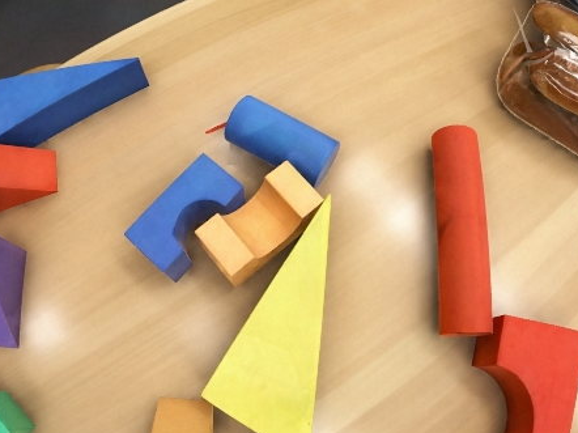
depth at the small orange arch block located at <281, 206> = 0.27 metres
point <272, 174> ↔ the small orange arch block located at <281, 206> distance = 0.02 metres
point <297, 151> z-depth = 0.28 metres
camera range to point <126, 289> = 0.28 metres
